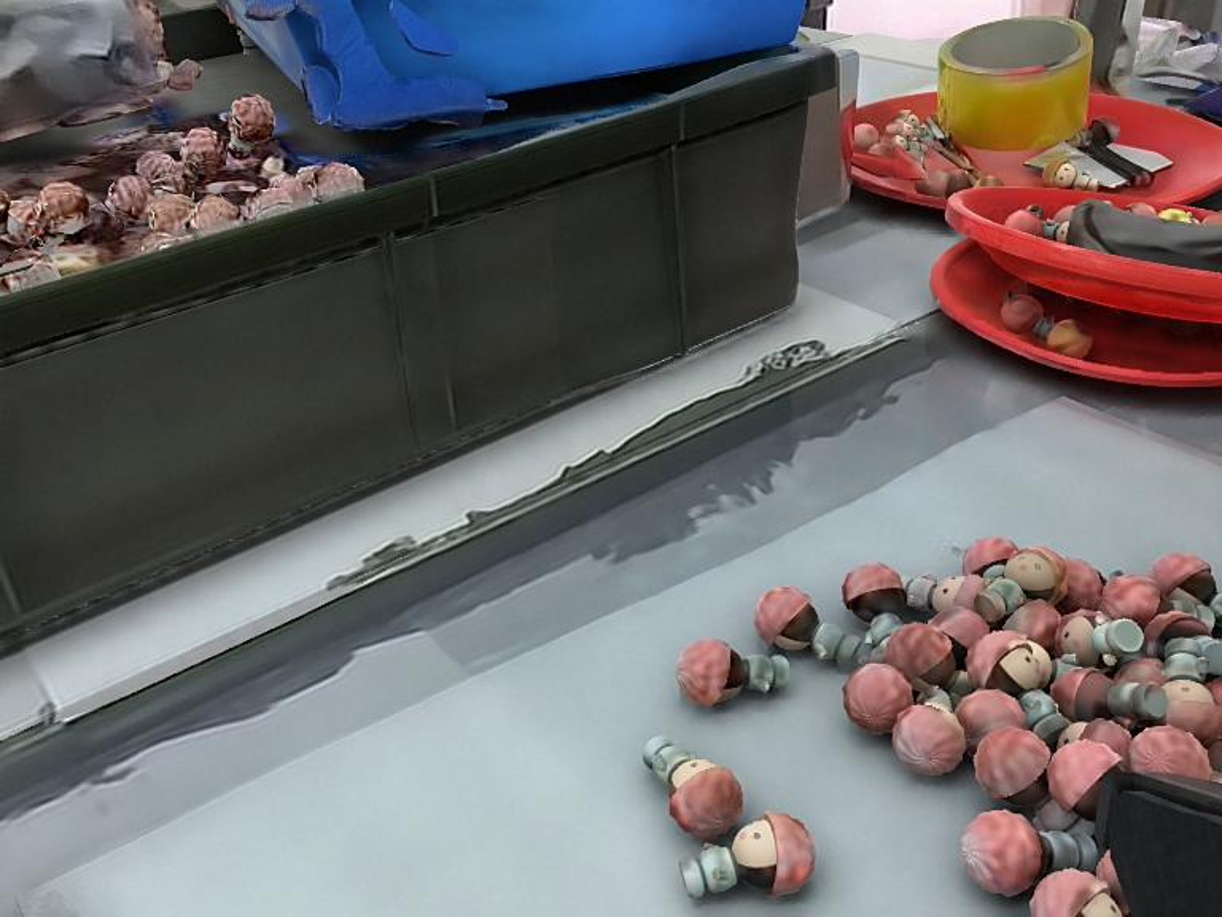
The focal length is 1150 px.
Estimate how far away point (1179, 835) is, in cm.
7.2
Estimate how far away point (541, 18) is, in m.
0.471
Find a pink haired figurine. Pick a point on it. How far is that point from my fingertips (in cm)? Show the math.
Where the fingertips would meet: pixel (542, 803), depth ≈ 8.4 cm
Pink haired figurine: pixel (713, 803), depth ≈ 29.0 cm
Forward = object depth − fingertip depth = 29.0 − 8.4 = 20.6 cm
Right of the fingertips ≈ 3.1 cm
Down from the fingertips ≈ 6.1 cm
Total distance = √(forward² + right² + down²) = √(20.6² + 3.1² + 6.1²) = 21.7 cm
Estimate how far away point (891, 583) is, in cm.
35.6
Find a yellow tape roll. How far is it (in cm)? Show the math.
Position in the image: (984, 96)
Edge pixels: (937, 83), (1089, 83)
Span in pixels = 1089 − 937 = 152 px
True span ≈ 9.0 cm
Distance = focal length × true span / span in pixels = 1150 × 9.0 / 152 = 68.1 cm
